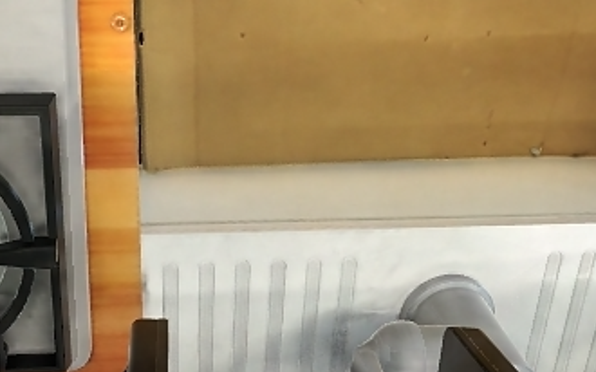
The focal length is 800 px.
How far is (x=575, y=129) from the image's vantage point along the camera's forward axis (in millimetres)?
522

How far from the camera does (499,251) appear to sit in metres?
0.425

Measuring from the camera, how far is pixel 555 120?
51.7cm

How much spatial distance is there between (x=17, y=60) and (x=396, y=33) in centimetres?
22.2

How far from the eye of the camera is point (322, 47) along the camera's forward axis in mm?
460

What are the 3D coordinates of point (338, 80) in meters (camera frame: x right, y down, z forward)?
(0.022, -0.060, 0.471)

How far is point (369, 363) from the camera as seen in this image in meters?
0.364

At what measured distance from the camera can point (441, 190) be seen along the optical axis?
0.464m

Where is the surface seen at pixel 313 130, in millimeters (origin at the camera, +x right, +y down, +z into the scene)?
(8, -32, 481)

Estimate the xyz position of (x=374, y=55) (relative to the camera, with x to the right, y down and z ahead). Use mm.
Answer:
(42, -73, 468)

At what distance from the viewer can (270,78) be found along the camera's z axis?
0.460 metres

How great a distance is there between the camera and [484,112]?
0.504 meters

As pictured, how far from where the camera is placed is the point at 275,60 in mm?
457
